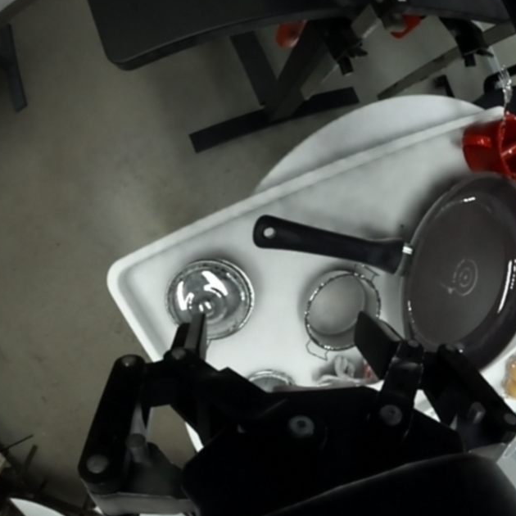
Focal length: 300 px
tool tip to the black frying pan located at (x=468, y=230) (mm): 376
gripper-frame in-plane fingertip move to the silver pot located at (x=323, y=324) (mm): right 96, down 99
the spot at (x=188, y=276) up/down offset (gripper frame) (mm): down 22
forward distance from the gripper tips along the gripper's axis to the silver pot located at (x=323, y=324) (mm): 180
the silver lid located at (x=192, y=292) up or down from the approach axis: down
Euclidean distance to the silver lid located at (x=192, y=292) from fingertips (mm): 162
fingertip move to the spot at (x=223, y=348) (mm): left 35, down 132, forward 179
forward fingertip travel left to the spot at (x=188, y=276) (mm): 145
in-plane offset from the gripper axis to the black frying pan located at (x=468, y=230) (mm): right 325, up 37
